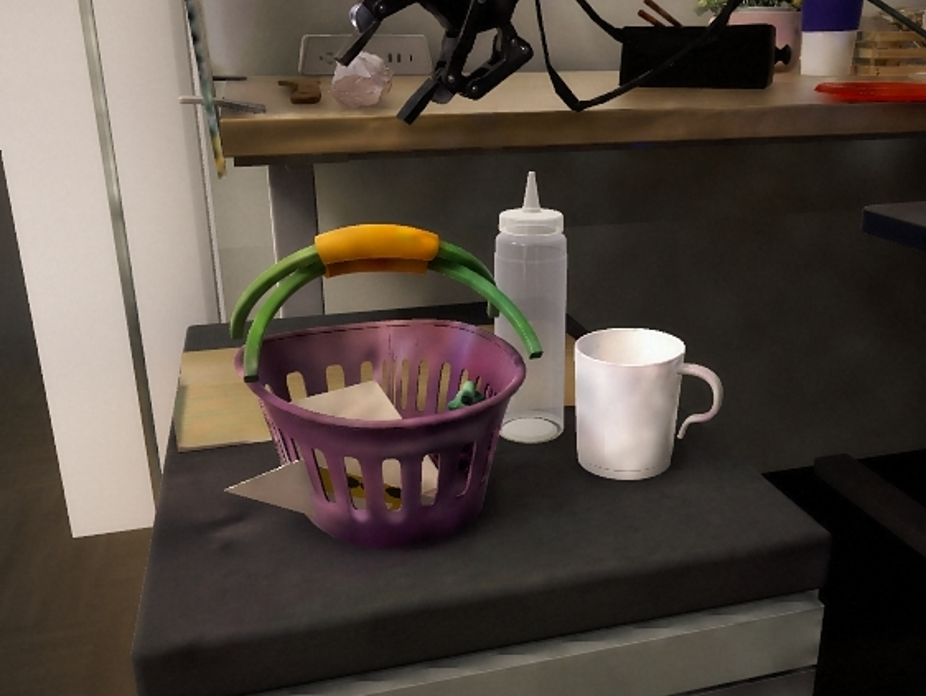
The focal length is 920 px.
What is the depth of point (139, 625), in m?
0.458
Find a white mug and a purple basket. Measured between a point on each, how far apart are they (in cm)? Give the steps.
White mug: at (612, 401), depth ≈ 58.6 cm
Purple basket: at (310, 357), depth ≈ 64.8 cm
Offset across the image ≈ 21.0 cm
Depth offset = 64.8 - 58.6 = 6.2 cm
Total distance = √(offset across the image² + depth offset²) = √(21.0² + 6.2²) = 21.9 cm
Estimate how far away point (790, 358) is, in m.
1.829
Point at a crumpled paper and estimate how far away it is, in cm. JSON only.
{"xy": [358, 86], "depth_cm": 76.2}
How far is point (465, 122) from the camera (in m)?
0.729
